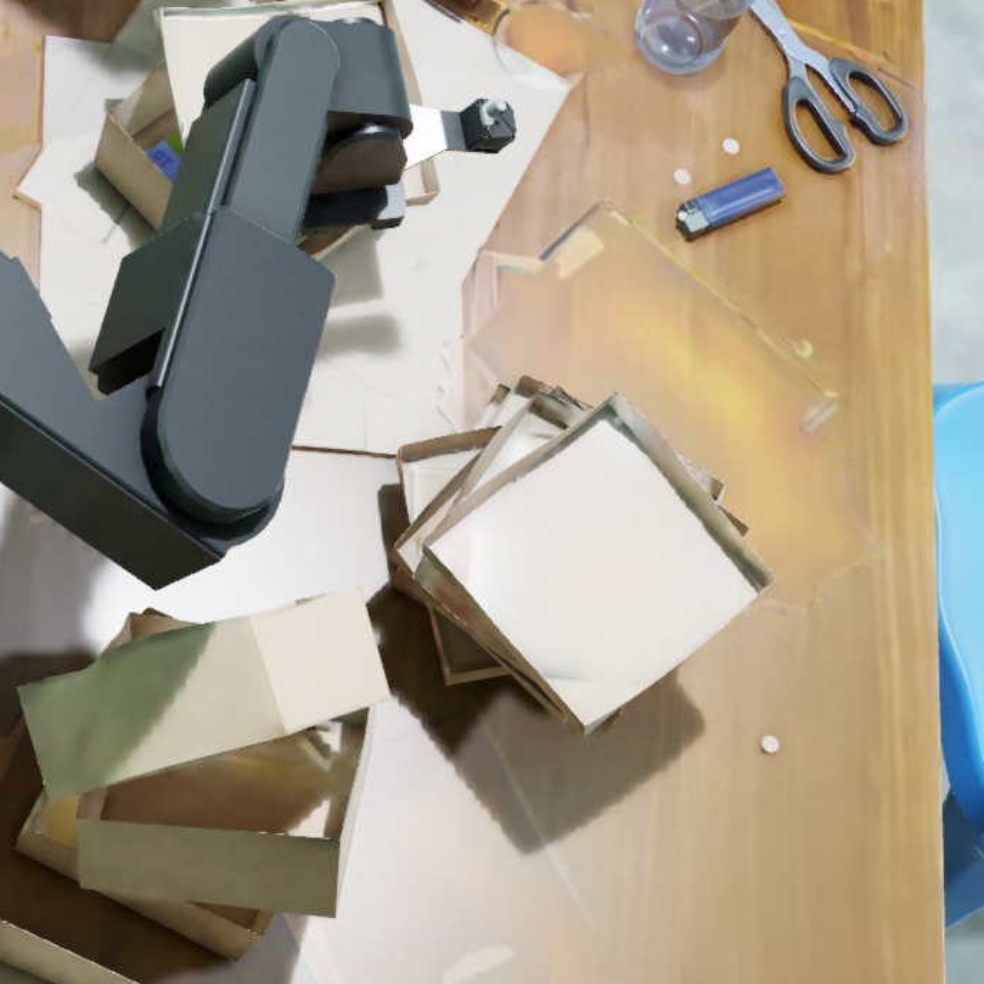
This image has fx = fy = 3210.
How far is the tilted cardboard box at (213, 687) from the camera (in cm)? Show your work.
Actual size ≈ 20.8 cm
Edges: (31, 737), (375, 644)
Size in the image = √((375 - 31)² + (737 - 644)²) = 356 px
Depth = focal length · actual size / size in the image = 3210 · 20.8 / 356 = 187.6 cm
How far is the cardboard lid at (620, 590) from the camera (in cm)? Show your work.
Actual size ≈ 15.8 cm
Edges: (516, 461), (679, 663)
Size in the image = √((679 - 516)² + (663 - 461)²) = 260 px
Depth = focal length · actual size / size in the image = 3210 · 15.8 / 260 = 195.1 cm
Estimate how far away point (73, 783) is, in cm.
176.8
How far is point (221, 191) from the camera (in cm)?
172.6
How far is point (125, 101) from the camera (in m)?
2.06
